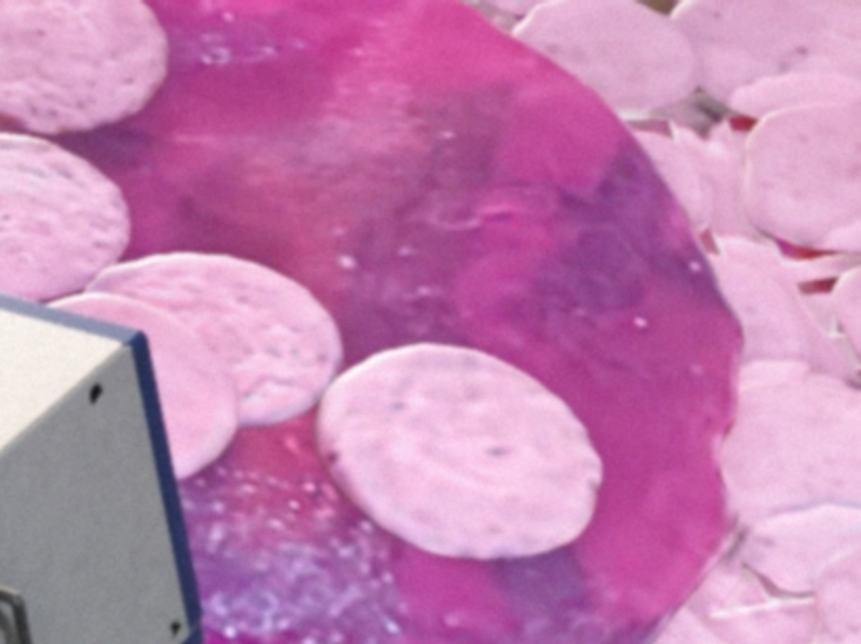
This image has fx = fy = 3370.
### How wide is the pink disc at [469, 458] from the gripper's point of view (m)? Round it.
0.09 m

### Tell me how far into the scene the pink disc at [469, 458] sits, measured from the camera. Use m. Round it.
Close to 0.98 m.

